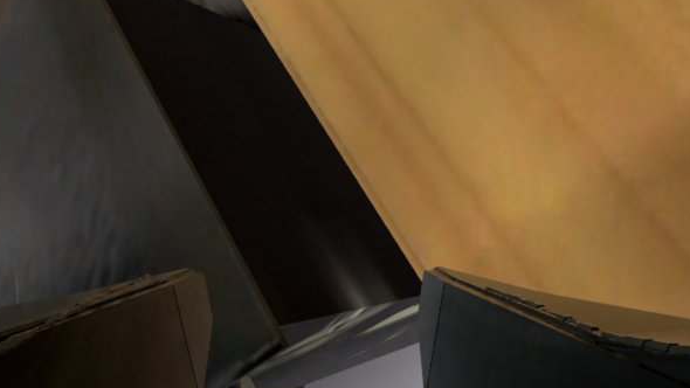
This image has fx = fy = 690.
The distance from the camera to the point at (112, 172) exceeds that to the point at (512, 368) by twenty-two centimetres.
The distance from the camera to the point at (85, 383) is six centimetres.
The camera depth at the point at (28, 55) is thirty-one centimetres.
